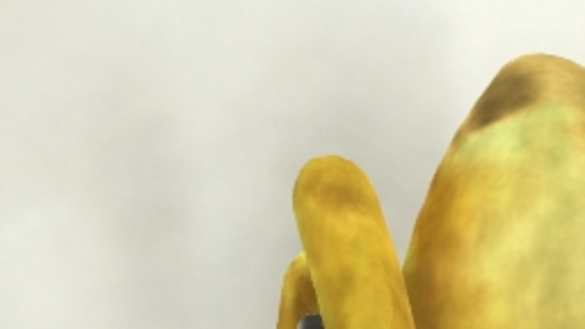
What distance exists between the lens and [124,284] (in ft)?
0.811

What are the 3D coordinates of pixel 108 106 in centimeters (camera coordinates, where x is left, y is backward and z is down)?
(4.0, -23.7, -1.3)

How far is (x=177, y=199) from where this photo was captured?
24.2 centimetres

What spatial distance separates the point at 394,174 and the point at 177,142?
4.9 centimetres

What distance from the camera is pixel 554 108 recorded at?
16.7 cm

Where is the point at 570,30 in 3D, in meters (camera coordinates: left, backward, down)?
(-0.059, -0.231, -0.028)

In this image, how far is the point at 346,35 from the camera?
23.3 cm

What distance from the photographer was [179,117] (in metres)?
0.238

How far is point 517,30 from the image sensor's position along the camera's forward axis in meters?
0.232

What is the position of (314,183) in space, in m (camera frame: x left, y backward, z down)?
(-0.003, -0.155, 0.003)

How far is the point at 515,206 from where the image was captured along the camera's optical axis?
0.158 meters

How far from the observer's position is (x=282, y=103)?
23.6 centimetres

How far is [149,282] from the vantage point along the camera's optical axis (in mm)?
247
